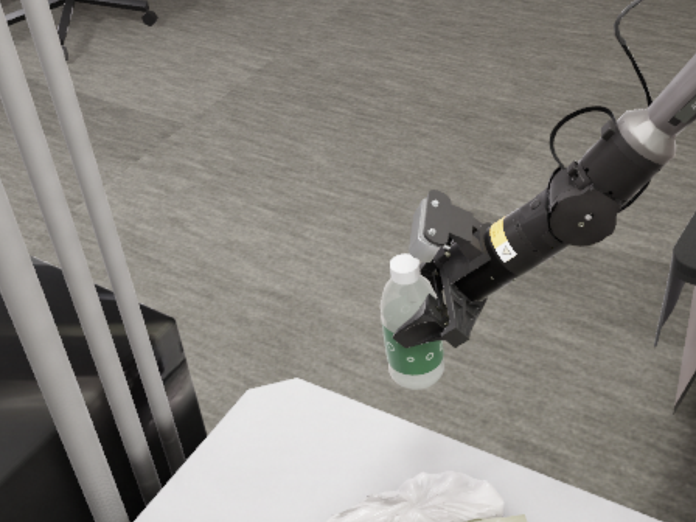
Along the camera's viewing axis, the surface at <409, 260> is 1.00m out.
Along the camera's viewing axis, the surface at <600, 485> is 1.85m out.
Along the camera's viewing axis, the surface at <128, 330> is 1.16m out.
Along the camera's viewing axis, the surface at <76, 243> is 1.02m out.
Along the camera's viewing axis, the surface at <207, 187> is 2.74m out.
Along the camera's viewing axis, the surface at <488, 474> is 1.20m out.
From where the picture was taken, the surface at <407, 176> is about 2.69m away.
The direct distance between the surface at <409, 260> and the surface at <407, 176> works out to 1.70m.
